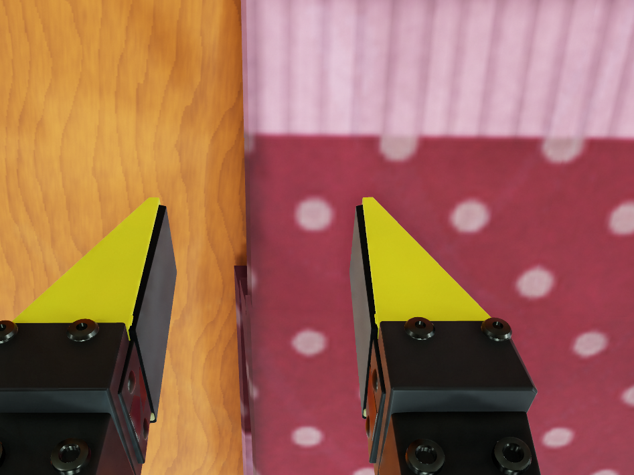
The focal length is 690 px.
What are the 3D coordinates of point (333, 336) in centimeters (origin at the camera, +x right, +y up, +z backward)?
(0.4, -2.5, -17.6)

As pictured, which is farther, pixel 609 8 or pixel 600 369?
pixel 600 369

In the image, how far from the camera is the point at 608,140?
15.2 centimetres

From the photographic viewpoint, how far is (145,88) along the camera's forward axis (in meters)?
0.15

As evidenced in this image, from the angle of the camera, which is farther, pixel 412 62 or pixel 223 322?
pixel 223 322

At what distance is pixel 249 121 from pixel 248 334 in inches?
2.29

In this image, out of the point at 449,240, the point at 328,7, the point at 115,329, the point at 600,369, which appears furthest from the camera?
the point at 600,369

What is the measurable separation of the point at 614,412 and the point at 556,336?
1.40 inches

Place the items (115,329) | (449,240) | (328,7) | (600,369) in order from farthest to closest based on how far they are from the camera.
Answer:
(600,369)
(449,240)
(328,7)
(115,329)

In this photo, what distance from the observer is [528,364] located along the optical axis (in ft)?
0.60

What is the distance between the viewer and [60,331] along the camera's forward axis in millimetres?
101

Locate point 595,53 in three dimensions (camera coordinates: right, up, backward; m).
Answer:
(0.057, 0.038, -0.143)

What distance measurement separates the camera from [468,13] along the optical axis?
13.8cm

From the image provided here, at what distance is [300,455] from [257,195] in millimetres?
87

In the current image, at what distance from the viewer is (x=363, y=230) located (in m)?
0.13

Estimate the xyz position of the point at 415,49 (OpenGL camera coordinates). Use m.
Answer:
(0.020, 0.039, -0.141)

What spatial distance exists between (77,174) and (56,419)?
8.0 cm

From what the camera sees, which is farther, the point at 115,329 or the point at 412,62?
the point at 412,62

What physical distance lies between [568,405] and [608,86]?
9.1cm

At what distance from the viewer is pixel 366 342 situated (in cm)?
11.3

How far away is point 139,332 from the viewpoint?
0.11 meters

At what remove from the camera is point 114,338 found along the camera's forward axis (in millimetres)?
100

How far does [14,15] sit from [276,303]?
8.8 cm
